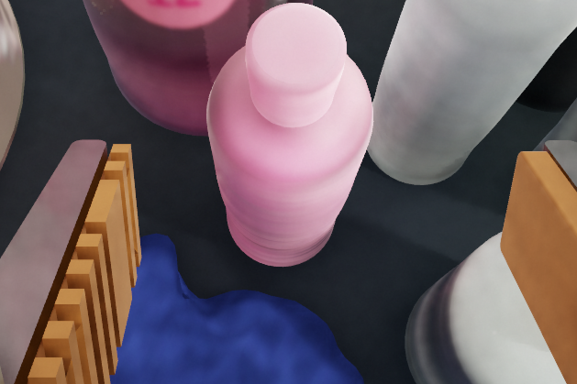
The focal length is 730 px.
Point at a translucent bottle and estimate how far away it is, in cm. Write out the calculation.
Position in the image: (450, 105)
Edges: (396, 27), (536, 74)
Apparent size = sqrt((536 - 396)**2 + (74 - 27)**2) = 148 px
Actual size ~ 3.3 cm
Depth = focal length * actual size / apparent size = 730 * 3.3 / 148 = 16.3 cm
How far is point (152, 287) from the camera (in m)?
0.209
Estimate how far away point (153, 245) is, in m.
0.218
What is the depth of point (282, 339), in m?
0.199
